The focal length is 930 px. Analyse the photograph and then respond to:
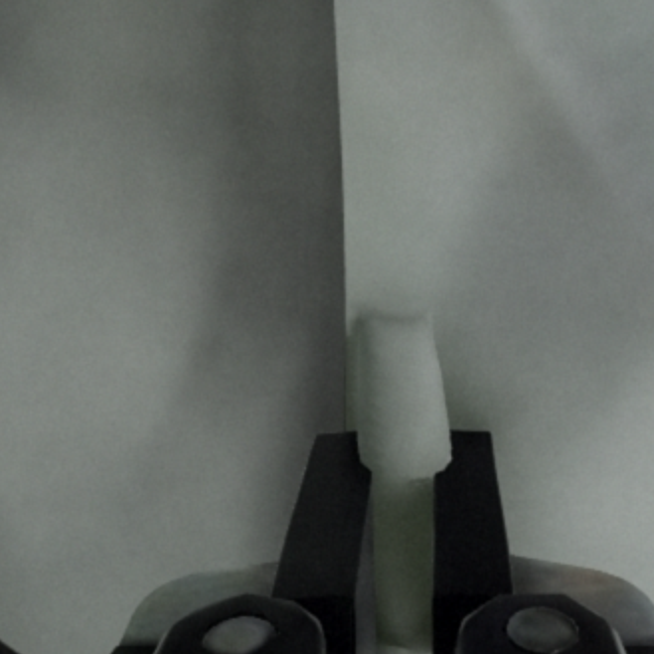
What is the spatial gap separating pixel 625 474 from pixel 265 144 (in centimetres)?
6.9

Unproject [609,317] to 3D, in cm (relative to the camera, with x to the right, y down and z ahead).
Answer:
(3.1, -0.1, 10.1)

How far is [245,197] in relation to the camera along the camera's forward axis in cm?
14.0

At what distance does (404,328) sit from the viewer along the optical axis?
10.1 cm

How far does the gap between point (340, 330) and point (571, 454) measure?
0.155 feet

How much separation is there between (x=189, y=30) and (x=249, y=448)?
0.212ft

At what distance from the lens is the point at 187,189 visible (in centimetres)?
14.1

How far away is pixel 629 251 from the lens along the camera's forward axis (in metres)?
0.098

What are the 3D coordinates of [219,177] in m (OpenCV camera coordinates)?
(-0.016, -0.022, 0.140)

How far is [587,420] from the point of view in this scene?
4.19 inches

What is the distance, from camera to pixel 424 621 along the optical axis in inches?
4.00

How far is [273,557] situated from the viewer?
0.157 metres

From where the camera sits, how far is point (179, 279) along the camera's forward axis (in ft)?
0.476

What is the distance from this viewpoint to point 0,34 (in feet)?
0.451

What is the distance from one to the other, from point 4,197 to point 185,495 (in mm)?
54

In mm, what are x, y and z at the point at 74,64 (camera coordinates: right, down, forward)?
(-36, -38, 137)
